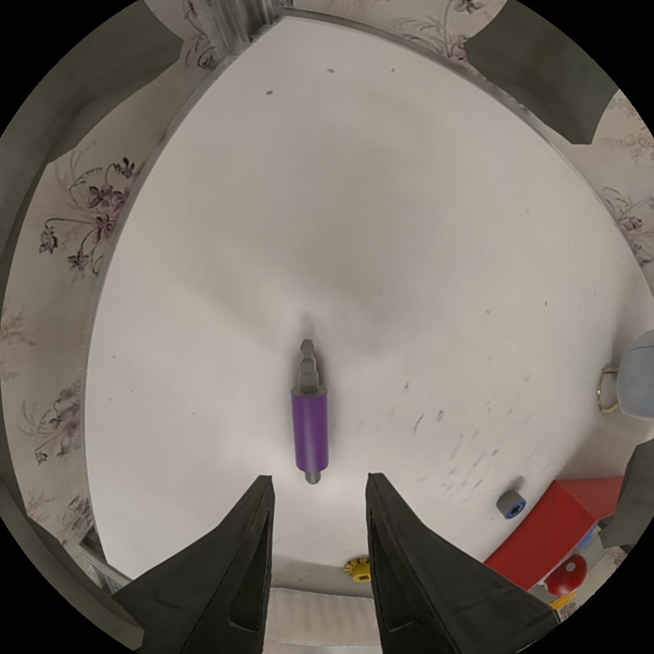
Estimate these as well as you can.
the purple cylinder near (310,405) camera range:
0.114m
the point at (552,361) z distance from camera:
0.132m
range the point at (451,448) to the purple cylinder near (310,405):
0.099m
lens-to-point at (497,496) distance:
0.147m
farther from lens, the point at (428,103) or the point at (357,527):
the point at (357,527)
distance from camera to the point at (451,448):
0.139m
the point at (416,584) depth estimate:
0.032m
